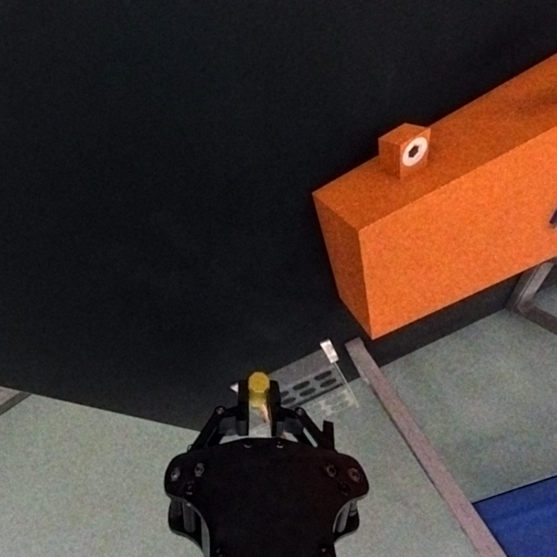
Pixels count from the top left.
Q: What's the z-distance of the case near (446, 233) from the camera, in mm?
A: The depth is 179 mm.
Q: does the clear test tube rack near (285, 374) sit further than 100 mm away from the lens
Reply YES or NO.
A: YES
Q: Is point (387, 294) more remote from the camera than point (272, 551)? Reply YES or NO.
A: YES
